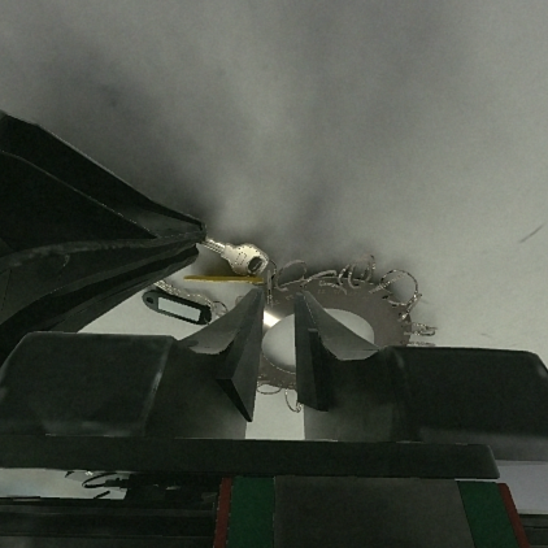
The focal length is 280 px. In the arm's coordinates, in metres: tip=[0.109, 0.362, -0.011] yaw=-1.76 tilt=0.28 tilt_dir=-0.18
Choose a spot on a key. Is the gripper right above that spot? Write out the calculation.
Key: pixel (238, 257)
Spot straight below the gripper: (280, 252)
Offset right in the picture ≈ -0.025 m
Offset up in the picture ≈ 0.002 m
Picture right, in the arm's axes = (cos(yaw), sin(yaw)) = (cos(-1.76), sin(-1.76)) = (-0.188, -0.982)
Picture up, in the arm's axes = (-sin(yaw), cos(yaw)) = (0.982, -0.188)
Move = offset right × picture right + offset up × picture up = -0.025 × (-0.188, -0.982) + 0.002 × (0.982, -0.188) = (0.007, 0.024) m
Target = tip + move = (0.109, 0.362) + (0.007, 0.024) = (0.116, 0.386) m
Length of the move = √(0.007² + 0.024²) = 0.025 m
Lined up (within 0.02 m)? 0.025 ≥ 0.02, so no
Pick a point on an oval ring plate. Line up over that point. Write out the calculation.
Oval ring plate: pixel (385, 326)
Spot straight below the gripper: (280, 252)
Offset right in the picture ≈ 0.076 m
Offset up in the picture ≈ -0.057 m
Picture right, in the arm's axes = (cos(yaw), sin(yaw)) = (cos(-1.76), sin(-1.76)) = (-0.188, -0.982)
Picture up, in the arm's axes = (-sin(yaw), cos(yaw)) = (0.982, -0.188)
Move = offset right × picture right + offset up × picture up = 0.076 × (-0.188, -0.982) + (-0.057) × (0.982, -0.188) = (-0.070, -0.064) m
Target = tip + move = (0.109, 0.362) + (-0.070, -0.064) = (0.039, 0.298) m
Length of the move = √((-0.070)² + (-0.064)²) = 0.095 m
Lined up before moving (within 0.02 m)? 0.095 ≥ 0.02, so no
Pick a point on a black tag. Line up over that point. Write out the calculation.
Black tag: pixel (199, 312)
Spot straight below the gripper: (280, 252)
Offset right in the picture ≈ -0.057 m
Offset up in the picture ≈ -0.048 m
Picture right, in the arm's axes = (cos(yaw), sin(yaw)) = (cos(-1.76), sin(-1.76)) = (-0.188, -0.982)
Picture up, in the arm's axes = (-sin(yaw), cos(yaw)) = (0.982, -0.188)
Move = offset right × picture right + offset up × picture up = -0.057 × (-0.188, -0.982) + (-0.048) × (0.982, -0.188) = (-0.036, 0.065) m
Target = tip + move = (0.109, 0.362) + (-0.036, 0.065) = (0.073, 0.427) m
Length of the move = √((-0.036)² + 0.065²) = 0.074 m
Lined up before moving (within 0.02 m)? 0.074 ≥ 0.02, so no
